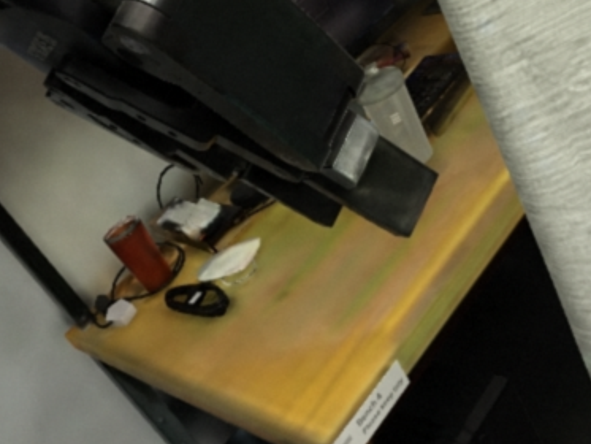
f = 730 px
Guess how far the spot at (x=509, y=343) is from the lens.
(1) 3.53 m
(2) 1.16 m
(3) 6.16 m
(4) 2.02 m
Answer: 4
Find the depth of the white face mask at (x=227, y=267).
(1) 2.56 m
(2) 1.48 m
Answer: 2
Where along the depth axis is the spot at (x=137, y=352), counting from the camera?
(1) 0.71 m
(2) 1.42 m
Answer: 2
